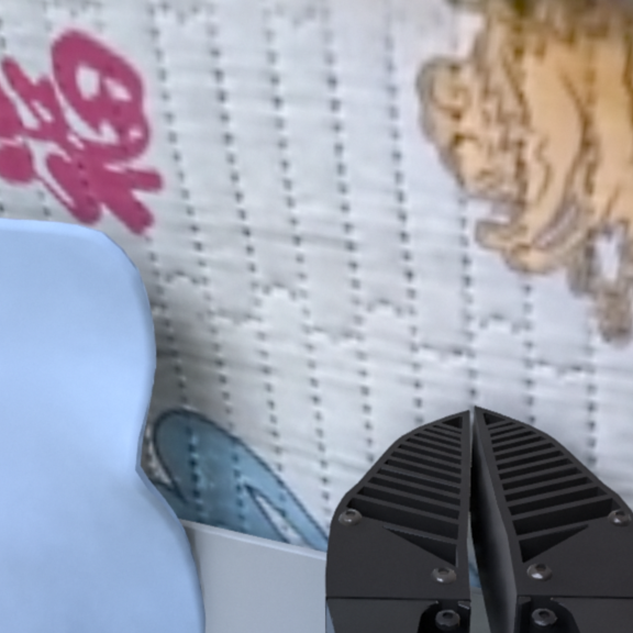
> Verify: TCP axis passes within 5 cm of the spot at pixel (x=107, y=588). Return a boolean.
False
> So if I just push forward from here, do I pass within 4 cm of the spot at pixel (x=115, y=322)? Return a boolean.
False
> Say the move that gets the fingers lined up with the spot at pixel (x=79, y=245). I need it in cm. Roughly is fine. Number only. Use signs: + is right and up.
[-8, 5]
